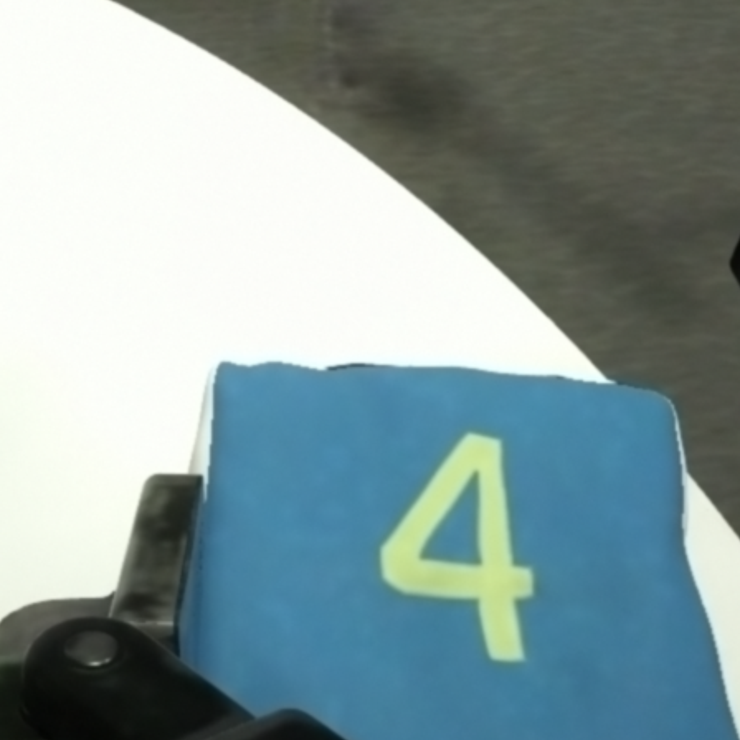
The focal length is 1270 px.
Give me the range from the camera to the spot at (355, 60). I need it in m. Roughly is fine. The distance between the lens and the spot at (355, 60) is 1.61 m.
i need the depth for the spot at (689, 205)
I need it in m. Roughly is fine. The distance from the camera to the spot at (689, 205) comes out to 1.48 m.
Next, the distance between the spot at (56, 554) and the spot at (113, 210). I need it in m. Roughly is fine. Taking depth into account, the spot at (56, 554) and the spot at (113, 210) are 0.11 m apart.
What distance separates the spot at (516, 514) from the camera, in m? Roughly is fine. In this image, the depth of the spot at (516, 514) is roughly 0.19 m.
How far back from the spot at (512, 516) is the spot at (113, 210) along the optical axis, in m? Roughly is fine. Taking the spot at (512, 516) as the reference, the spot at (113, 210) is farther away by 0.15 m.
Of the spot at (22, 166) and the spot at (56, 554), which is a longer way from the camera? Measured from the camera, the farther of the spot at (22, 166) and the spot at (56, 554) is the spot at (22, 166).
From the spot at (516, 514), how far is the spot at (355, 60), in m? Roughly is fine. The actual distance between the spot at (516, 514) and the spot at (355, 60) is close to 1.47 m.
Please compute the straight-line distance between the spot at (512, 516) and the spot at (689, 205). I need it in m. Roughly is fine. The estimated distance from the spot at (689, 205) to the spot at (512, 516) is 1.34 m.
